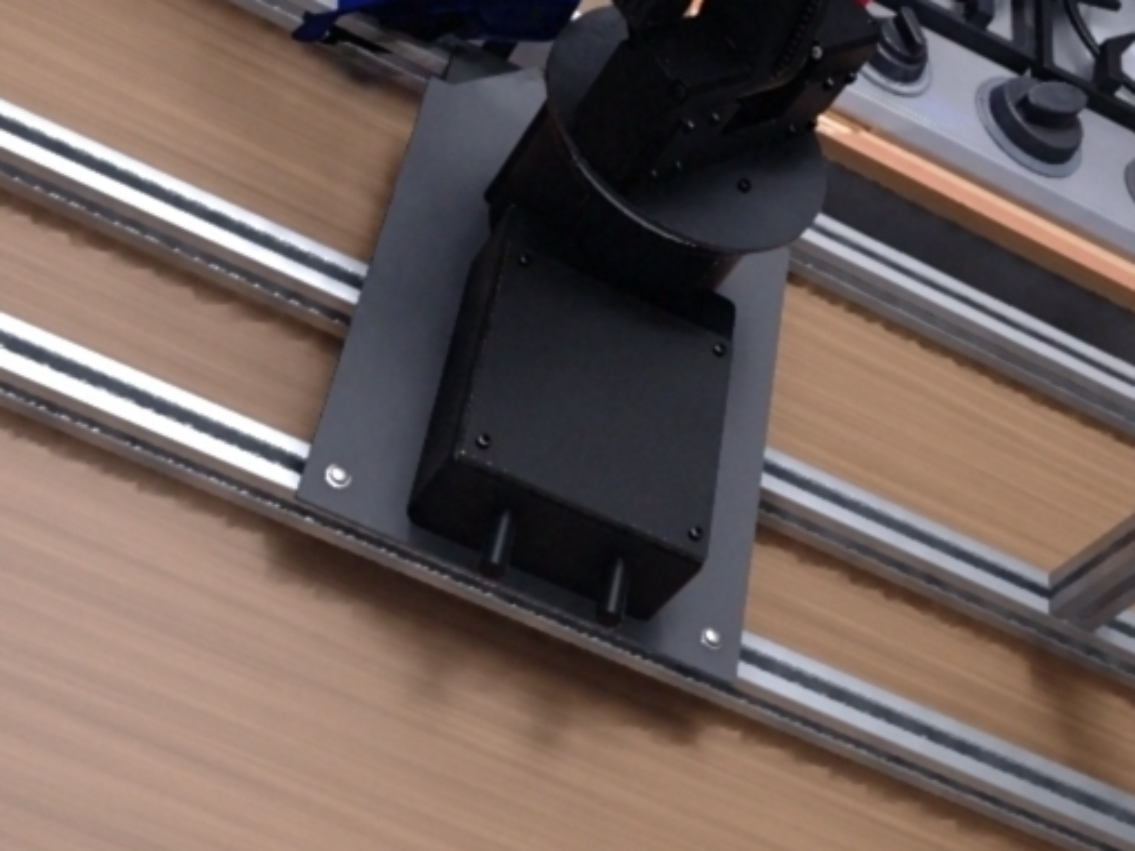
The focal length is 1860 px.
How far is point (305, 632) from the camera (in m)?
0.585
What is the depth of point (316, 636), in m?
0.586
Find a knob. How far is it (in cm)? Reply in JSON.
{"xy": [1040, 134], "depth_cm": 85.6}
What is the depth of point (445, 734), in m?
0.587
